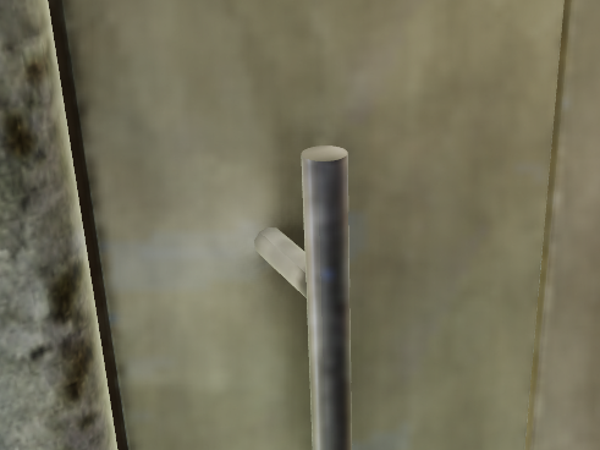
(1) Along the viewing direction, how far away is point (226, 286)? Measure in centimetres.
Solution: 22.4 cm
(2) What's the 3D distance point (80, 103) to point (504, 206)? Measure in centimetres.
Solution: 12.4 cm
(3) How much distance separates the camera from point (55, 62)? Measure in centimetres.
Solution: 16.1 cm
